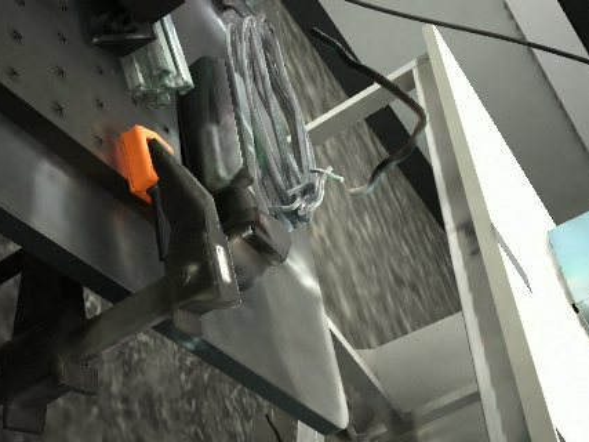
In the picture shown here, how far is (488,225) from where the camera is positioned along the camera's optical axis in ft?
3.639

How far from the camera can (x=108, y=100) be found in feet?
1.336

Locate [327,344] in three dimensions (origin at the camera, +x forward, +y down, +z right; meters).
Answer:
(0.545, 0.081, 0.022)

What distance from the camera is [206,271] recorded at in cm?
34.4

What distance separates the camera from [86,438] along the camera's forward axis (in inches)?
56.65

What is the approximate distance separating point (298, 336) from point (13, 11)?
0.249 metres

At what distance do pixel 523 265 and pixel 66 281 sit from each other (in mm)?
883

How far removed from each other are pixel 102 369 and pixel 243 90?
1158mm

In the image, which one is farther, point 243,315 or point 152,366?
point 152,366

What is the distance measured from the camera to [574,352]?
3.933 ft

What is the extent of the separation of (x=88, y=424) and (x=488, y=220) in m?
0.793

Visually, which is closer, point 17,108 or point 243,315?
point 17,108

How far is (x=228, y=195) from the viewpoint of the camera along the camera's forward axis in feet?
1.423

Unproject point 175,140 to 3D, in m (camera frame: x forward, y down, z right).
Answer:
(0.453, -0.044, -0.064)

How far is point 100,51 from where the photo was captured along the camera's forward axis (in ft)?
1.392

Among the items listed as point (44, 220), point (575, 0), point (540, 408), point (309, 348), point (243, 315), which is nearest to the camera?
point (44, 220)

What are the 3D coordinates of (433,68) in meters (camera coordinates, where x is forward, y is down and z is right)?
(1.594, -0.291, 0.266)

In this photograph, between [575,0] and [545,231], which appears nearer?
[575,0]

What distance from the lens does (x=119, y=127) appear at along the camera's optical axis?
403mm

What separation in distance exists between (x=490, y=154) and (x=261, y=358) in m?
1.144

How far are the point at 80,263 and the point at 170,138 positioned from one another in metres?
0.117

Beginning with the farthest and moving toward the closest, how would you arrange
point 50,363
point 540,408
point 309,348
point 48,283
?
point 540,408 > point 309,348 > point 48,283 > point 50,363

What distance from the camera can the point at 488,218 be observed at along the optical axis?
3.676 feet
